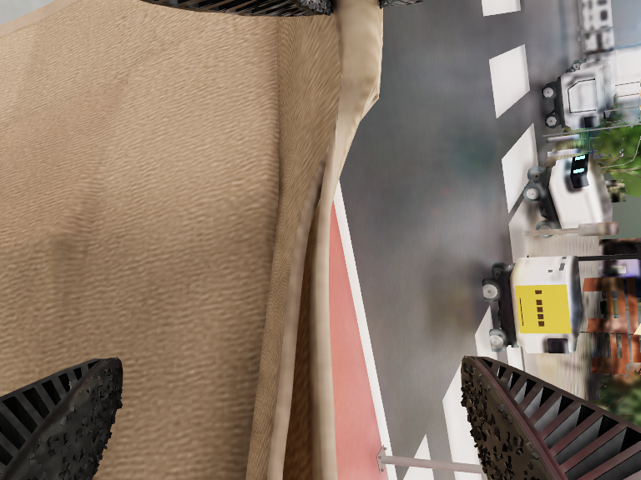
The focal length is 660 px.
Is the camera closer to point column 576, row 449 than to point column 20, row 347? yep
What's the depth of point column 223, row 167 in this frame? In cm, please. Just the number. 23.6
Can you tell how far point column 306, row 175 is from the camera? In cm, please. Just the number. 16.3
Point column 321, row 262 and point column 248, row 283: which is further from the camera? point column 248, row 283
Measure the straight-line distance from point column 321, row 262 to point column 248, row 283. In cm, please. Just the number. 9.2
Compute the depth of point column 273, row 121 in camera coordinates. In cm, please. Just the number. 23.9
